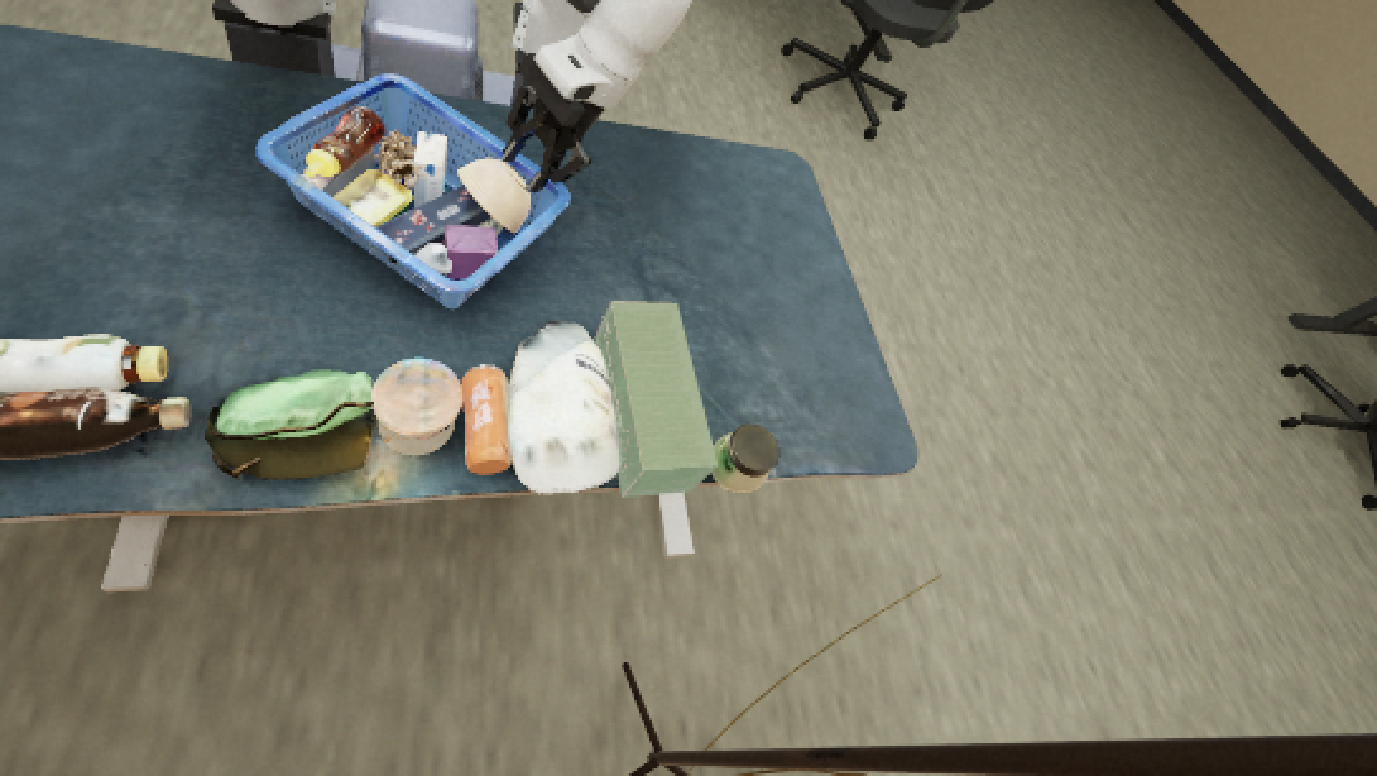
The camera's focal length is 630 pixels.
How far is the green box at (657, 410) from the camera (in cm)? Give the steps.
Actual size ≈ 25.3 cm
Opposite edges: (641, 303), (670, 492)
Size in pixels = √((670 − 641)² + (492 − 303)²) = 191 px
Depth = focal length × actual size / size in pixels = 630 × 25.3 / 191 = 83.5 cm
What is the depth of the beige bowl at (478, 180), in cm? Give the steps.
Actual size ≈ 10.1 cm
Opposite edges: (472, 163), (526, 217)
Size in pixels = √((526 − 472)² + (217 − 163)²) = 76 px
Depth = focal length × actual size / size in pixels = 630 × 10.1 / 76 = 83.7 cm
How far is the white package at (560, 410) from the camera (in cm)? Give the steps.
Actual size ≈ 24.1 cm
Opposite edges: (552, 321), (569, 492)
Size in pixels = √((569 − 552)² + (492 − 321)²) = 172 px
Depth = focal length × actual size / size in pixels = 630 × 24.1 / 172 = 88.3 cm
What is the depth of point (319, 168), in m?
0.818
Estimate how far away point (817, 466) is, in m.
0.928
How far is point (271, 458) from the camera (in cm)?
70.4
